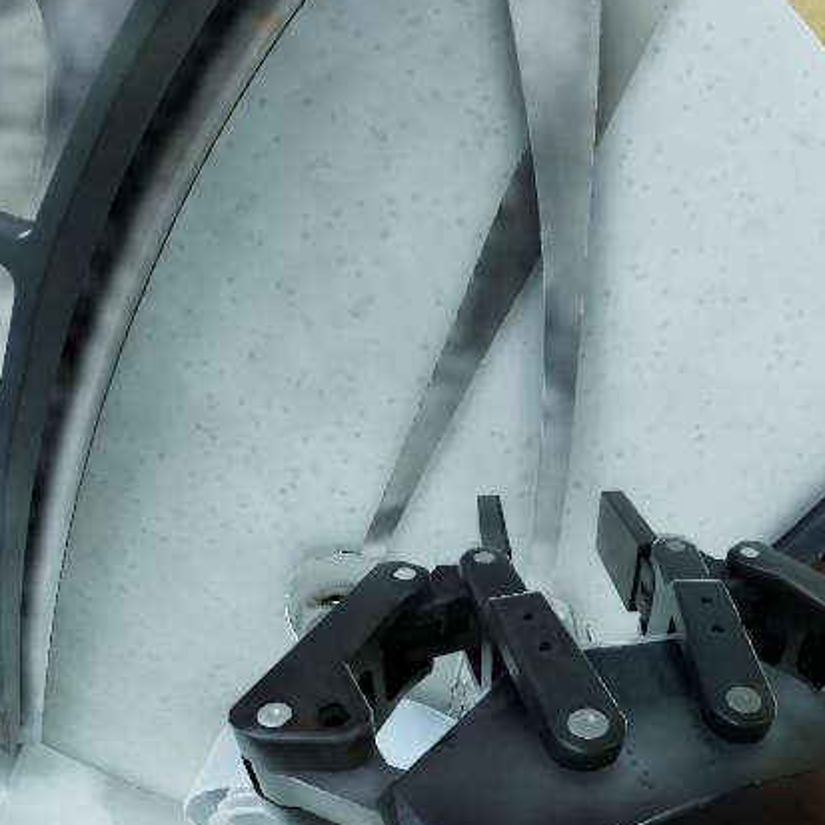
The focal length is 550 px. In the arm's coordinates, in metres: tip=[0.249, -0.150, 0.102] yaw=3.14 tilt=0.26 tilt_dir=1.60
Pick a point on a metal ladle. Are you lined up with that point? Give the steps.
Metal ladle: pixel (452, 374)
Where the gripper would land: (543, 507)
Gap right in the picture ~ -0.028 m
Gap up in the picture ~ 0.042 m
Picture right, in the arm's axes = (cos(yaw), sin(yaw)) = (cos(3.14), sin(3.14)) = (-1.000, 0.002)
Picture up, in the arm's axes = (-sin(yaw), cos(yaw)) = (-0.002, -1.000)
Move = gap right * picture right + gap up * picture up = -0.028 * (-1.000, 0.002) + 0.042 * (-0.002, -1.000) = (0.028, -0.042) m
Target = tip + move = (0.249, -0.150) + (0.028, -0.042) = (0.277, -0.192) m
Distance to move = sqrt(0.028**2 + (-0.042)**2) = 0.050 m
Lined up (within 0.02 m)? 0.050 >= 0.02, so no
